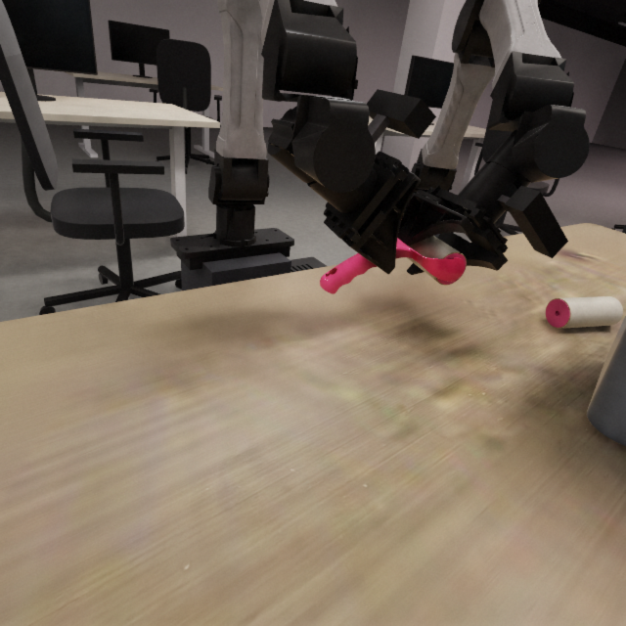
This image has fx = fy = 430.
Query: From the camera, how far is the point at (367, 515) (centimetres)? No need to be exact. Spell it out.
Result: Thirty-two centimetres.
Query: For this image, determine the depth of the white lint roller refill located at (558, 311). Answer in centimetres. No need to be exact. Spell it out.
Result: Sixty-one centimetres.
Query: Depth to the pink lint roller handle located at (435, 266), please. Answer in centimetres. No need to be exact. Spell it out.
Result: Fifty centimetres.
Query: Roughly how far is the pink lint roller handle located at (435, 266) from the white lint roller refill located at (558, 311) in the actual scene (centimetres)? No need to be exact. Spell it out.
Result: Twenty-four centimetres.
